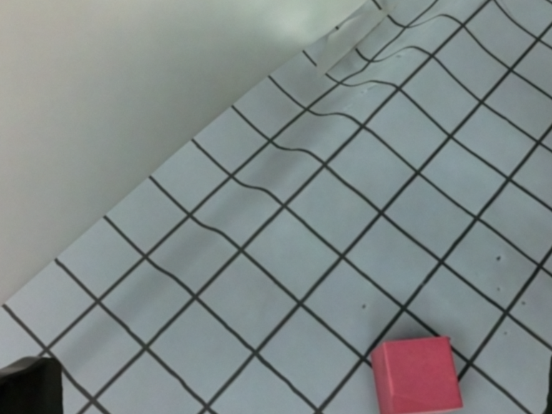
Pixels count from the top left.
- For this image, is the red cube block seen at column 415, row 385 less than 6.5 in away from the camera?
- no
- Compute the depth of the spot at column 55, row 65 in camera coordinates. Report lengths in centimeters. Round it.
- About 44 cm.
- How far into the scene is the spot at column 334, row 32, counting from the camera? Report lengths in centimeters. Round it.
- Looks like 47 cm.
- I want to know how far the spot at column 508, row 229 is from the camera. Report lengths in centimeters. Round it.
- Roughly 38 cm.
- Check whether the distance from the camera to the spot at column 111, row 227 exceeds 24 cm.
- yes
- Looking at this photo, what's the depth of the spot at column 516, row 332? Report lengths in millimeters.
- I'd say 353 mm.
